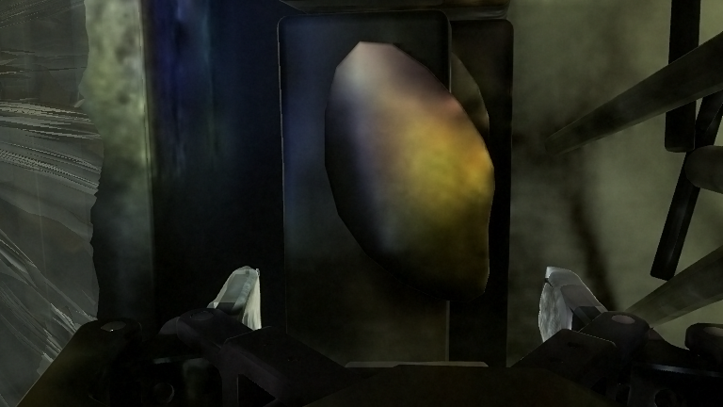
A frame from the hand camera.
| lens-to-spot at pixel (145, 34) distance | 16 centimetres. |
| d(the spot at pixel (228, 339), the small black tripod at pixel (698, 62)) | 11 centimetres. |
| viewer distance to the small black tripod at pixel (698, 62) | 12 centimetres. |
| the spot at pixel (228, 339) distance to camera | 13 centimetres. |
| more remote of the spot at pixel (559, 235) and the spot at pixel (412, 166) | The spot at pixel (559, 235). |
